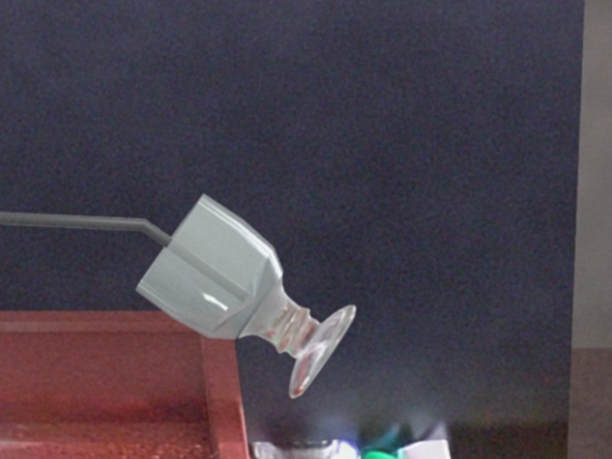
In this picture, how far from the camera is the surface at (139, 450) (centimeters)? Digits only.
242
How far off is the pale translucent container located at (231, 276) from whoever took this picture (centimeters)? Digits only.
193
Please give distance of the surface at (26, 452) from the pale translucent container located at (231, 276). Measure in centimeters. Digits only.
53
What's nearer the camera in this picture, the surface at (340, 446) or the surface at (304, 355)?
surface at (304, 355)
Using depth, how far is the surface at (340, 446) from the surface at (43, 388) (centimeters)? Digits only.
34
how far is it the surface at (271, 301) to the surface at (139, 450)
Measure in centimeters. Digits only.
50
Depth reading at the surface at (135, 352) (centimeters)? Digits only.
260
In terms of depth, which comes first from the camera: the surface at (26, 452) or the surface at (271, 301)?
surface at (271, 301)
